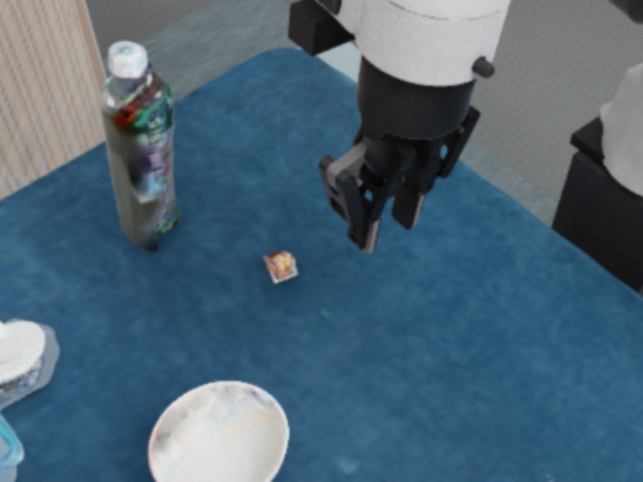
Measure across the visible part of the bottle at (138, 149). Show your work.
Real size: about 6.1 cm
Edges: (107, 153), (172, 145)
Size in the image = sqrt((172 - 107)^2 + (153 - 145)^2) = 65 px
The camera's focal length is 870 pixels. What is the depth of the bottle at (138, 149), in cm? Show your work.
Depth = focal length * real size / size in the image = 870 * 6.1 / 65 = 81.6 cm
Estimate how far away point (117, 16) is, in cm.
232.0
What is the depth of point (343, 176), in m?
0.566
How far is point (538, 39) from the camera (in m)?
2.296
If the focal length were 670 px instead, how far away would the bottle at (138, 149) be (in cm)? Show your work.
Depth = focal length * real size / size in the image = 670 * 6.1 / 65 = 62.9 cm
